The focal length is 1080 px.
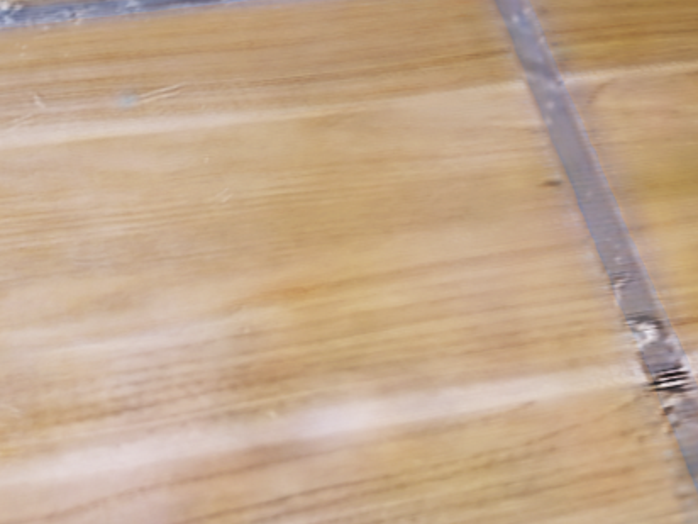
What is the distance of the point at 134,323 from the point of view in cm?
46.3

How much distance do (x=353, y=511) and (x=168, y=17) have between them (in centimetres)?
28.9

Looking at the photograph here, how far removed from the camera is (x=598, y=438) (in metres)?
0.444

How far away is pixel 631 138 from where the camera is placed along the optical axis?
0.542 metres

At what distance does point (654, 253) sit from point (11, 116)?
314mm

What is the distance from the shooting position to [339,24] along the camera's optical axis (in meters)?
0.577

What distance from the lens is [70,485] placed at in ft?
1.374

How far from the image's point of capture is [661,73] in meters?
0.570

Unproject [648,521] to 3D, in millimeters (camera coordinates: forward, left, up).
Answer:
(424, -119, -103)

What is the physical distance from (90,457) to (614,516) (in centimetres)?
20.8

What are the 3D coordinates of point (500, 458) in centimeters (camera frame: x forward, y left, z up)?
(43.6, -6.2, -8.0)

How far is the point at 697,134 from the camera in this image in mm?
547

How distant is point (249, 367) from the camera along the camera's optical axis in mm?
454

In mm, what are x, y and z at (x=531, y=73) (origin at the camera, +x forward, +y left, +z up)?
(565, -95, 98)

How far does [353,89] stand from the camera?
551 mm

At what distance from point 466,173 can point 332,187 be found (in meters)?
0.066
